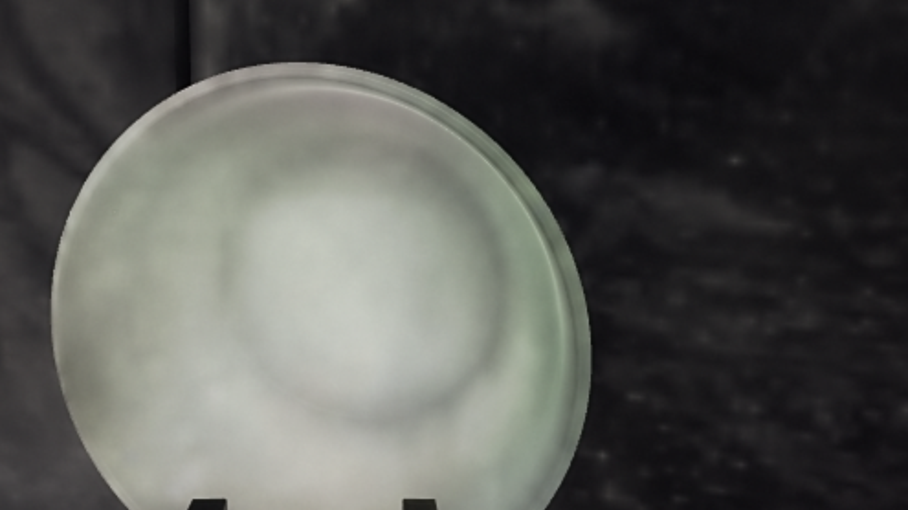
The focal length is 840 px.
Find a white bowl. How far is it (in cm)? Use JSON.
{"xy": [307, 232], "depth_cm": 21.9}
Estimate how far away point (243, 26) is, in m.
0.22
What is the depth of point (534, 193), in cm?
15.4
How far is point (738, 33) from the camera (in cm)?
19.0
